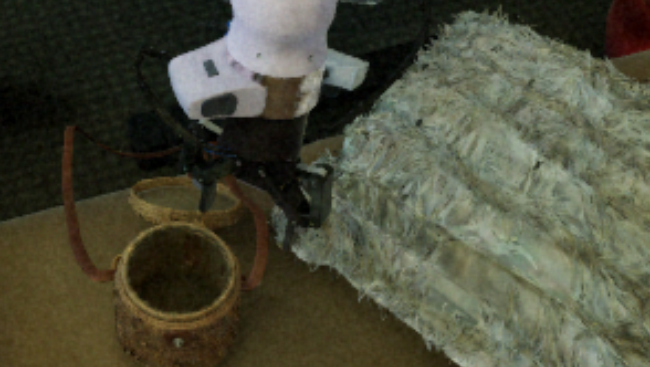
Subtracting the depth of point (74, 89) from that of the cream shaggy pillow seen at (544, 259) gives -0.82 metres.
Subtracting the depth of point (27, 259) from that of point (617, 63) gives 0.30 metres.
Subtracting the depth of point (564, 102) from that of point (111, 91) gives 0.72 metres.
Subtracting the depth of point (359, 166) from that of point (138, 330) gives -0.18 metres.
